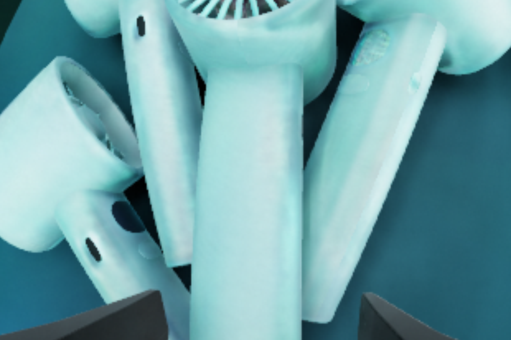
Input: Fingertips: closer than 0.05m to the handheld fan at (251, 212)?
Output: Yes.
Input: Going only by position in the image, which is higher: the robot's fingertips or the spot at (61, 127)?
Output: The spot at (61, 127).
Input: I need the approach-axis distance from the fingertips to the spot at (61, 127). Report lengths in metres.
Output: 0.024m.
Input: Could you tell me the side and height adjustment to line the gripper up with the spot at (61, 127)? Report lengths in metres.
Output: Left: 0.061m, up: 0.044m.
